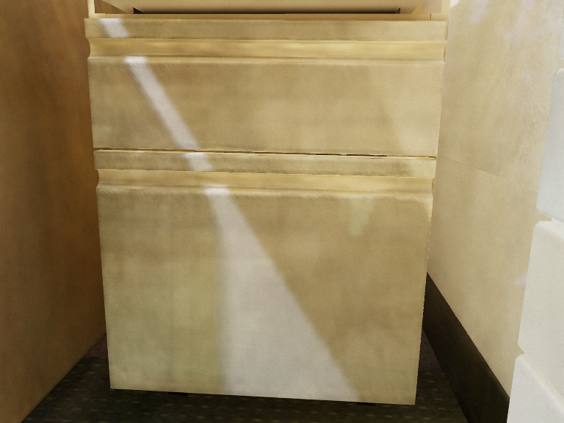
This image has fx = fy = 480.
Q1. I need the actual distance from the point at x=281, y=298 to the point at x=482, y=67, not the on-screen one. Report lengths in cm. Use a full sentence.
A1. From the point at x=281, y=298 to the point at x=482, y=67 it is 44.6 cm.

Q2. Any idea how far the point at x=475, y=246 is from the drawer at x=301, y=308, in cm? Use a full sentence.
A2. The distance from the point at x=475, y=246 to the drawer at x=301, y=308 is 29.7 cm.

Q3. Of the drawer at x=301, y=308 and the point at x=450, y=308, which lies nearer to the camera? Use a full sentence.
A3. Of the drawer at x=301, y=308 and the point at x=450, y=308, the shallower in depth is the drawer at x=301, y=308.

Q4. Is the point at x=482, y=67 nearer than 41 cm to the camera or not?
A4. no

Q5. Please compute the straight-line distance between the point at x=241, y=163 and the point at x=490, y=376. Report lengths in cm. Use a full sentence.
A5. The vector from the point at x=241, y=163 to the point at x=490, y=376 has a length of 42.2 cm.

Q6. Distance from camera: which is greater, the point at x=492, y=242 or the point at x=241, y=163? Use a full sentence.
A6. Comparing the point at x=241, y=163 and the point at x=492, y=242, the more distant object is the point at x=492, y=242.

